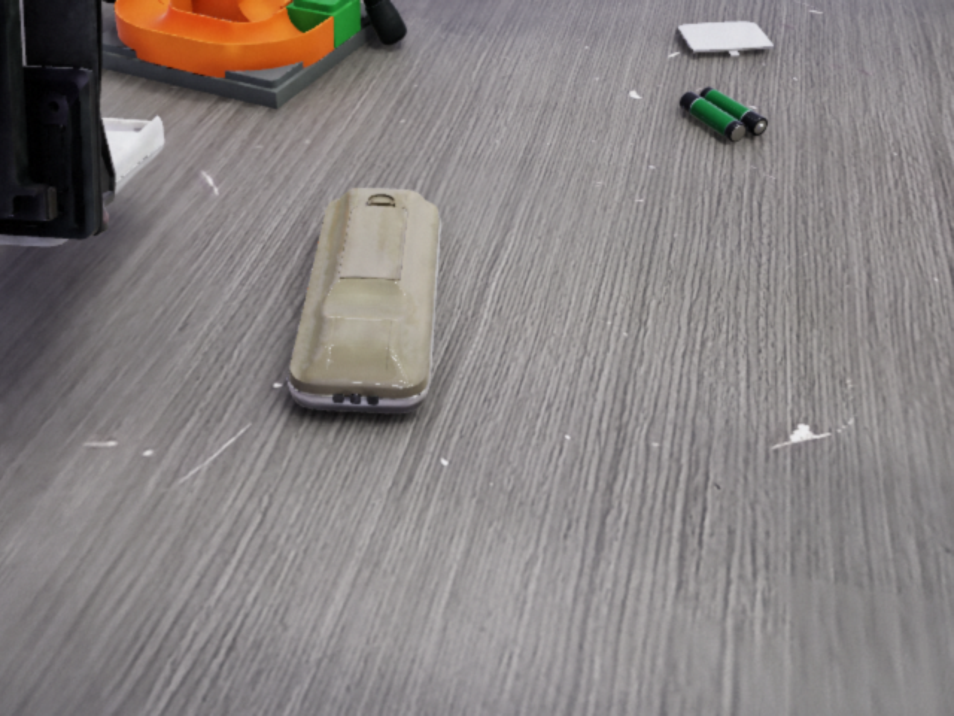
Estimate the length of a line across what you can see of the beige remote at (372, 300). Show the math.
Physical size ≈ 5.1 cm
Opposite edges: (305, 296), (435, 304)
Apparent size = √((435 − 305)² + (304 − 296)²) = 130 px
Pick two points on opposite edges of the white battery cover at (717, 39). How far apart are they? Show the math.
Physical size ≈ 5.0 cm
Opposite edges: (684, 39), (768, 39)
Apparent size = 768 − 684 = 84 px
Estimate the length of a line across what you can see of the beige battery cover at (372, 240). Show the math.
Physical size ≈ 2.4 cm
Opposite edges: (345, 237), (403, 244)
Apparent size = √((403 − 345)² + (244 − 237)²) = 58 px
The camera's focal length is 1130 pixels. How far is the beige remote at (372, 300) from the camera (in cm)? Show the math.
Distance = focal length × physical size / apparent size = 1130 × 5.1 / 130 = 44.3 cm
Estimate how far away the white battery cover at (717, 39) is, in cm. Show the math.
Distance = focal length × physical size / apparent size = 1130 × 5.0 / 84 = 67.3 cm
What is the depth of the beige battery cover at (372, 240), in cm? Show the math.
Distance = focal length × physical size / apparent size = 1130 × 2.4 / 58 = 46.8 cm
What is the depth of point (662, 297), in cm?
46.3
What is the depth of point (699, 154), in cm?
56.3
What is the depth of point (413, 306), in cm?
42.7
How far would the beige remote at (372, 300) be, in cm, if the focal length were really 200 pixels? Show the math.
Distance = focal length × physical size / apparent size = 200 × 5.1 / 130 = 7.8 cm
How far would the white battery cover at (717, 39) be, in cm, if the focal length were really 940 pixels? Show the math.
Distance = focal length × physical size / apparent size = 940 × 5.0 / 84 = 56.0 cm
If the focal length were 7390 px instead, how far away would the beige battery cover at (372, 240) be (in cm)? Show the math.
Distance = focal length × physical size / apparent size = 7390 × 2.4 / 58 = 305.8 cm
